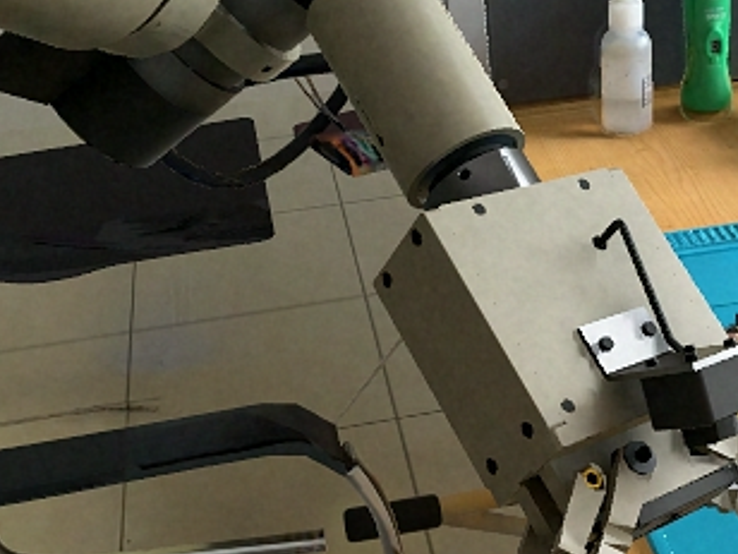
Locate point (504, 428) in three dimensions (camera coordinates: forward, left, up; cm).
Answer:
(38.5, -3.8, -4.3)

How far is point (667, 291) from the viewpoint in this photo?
415 mm

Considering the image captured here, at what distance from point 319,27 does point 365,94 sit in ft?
0.100

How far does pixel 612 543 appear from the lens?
1.183 ft

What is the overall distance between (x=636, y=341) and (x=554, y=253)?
0.036m

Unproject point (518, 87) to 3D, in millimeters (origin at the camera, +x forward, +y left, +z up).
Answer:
(1000, -110, 139)

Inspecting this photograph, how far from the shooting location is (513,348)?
379 mm

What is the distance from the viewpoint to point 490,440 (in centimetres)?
39.2

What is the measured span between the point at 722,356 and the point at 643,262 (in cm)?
6.3

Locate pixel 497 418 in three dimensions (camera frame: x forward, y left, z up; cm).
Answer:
(38.7, -3.6, -4.0)

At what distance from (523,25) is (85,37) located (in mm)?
611

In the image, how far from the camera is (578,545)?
358 mm

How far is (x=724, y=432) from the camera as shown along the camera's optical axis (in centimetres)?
36.5

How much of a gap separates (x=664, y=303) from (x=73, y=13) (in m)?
0.191

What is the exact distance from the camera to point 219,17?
0.462 m

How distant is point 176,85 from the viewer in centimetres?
48.0

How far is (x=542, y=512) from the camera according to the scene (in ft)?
1.255
